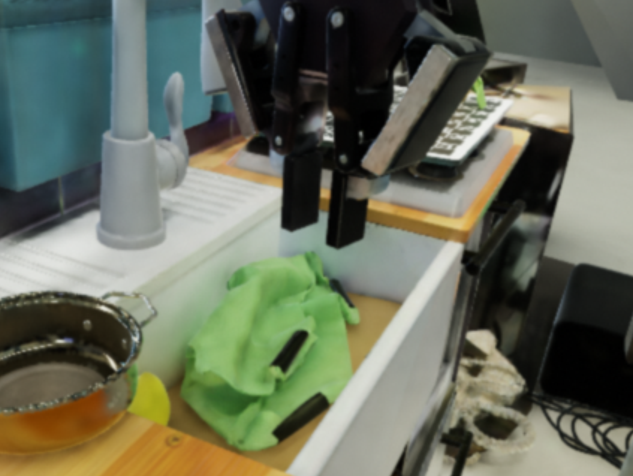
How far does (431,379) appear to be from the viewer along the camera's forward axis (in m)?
0.599

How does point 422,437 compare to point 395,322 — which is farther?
point 422,437

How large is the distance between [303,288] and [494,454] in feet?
2.372

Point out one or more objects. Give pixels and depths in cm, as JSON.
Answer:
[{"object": "metal pot", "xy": [60, 394], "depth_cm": 32.1}, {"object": "green cloth", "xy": [247, 386], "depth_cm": 44.5}]

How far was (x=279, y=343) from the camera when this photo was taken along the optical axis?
0.506m

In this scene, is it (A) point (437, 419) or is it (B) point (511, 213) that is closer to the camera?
(B) point (511, 213)

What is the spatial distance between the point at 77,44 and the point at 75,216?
0.451 feet

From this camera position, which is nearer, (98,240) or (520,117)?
(98,240)

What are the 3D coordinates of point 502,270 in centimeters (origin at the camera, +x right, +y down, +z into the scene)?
(38.4, 6.7, 142.6)

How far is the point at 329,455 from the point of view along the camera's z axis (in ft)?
1.062

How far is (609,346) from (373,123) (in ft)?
3.586

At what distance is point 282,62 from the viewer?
303 millimetres

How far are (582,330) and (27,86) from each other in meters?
1.114

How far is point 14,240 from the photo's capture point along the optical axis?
472 mm

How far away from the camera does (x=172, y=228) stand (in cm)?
51.6

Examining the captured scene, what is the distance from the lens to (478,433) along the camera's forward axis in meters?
1.099

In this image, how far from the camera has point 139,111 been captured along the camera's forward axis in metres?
0.453

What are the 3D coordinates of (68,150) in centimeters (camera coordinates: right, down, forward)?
(-16.7, -5.9, 46.1)
